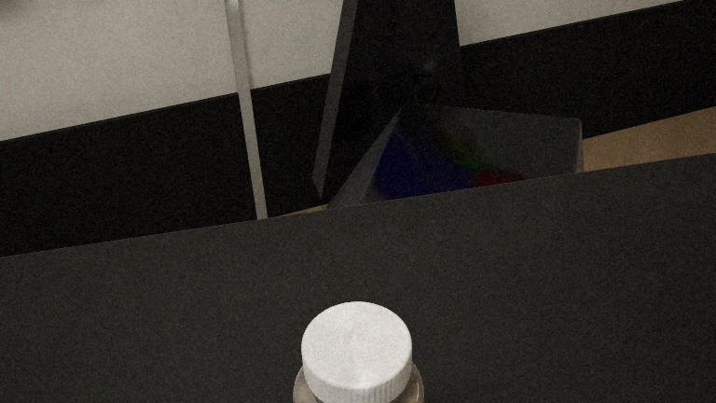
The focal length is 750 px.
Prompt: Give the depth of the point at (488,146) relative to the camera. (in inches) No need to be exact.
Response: 47 inches

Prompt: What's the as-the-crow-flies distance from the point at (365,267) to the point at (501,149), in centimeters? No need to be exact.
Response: 77 centimeters

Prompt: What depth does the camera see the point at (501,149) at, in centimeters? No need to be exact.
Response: 118 centimeters

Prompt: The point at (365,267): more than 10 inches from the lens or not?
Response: yes

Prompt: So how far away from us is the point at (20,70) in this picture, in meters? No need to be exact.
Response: 1.24 meters

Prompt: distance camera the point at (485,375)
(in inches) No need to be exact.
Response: 15 inches

